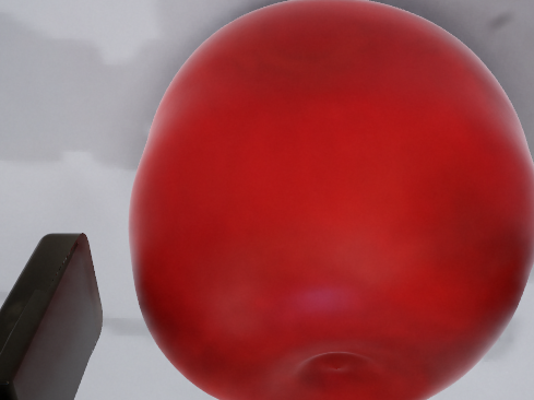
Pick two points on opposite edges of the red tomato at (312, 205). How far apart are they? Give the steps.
Physical span ≈ 6.7 cm
Edges: (143, 150), (529, 276)
Span in the image = sqrt((529 - 143)^2 + (276 - 150)^2) = 406 px
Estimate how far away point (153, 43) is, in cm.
16.4
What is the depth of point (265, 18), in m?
0.140
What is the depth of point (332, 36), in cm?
13.3
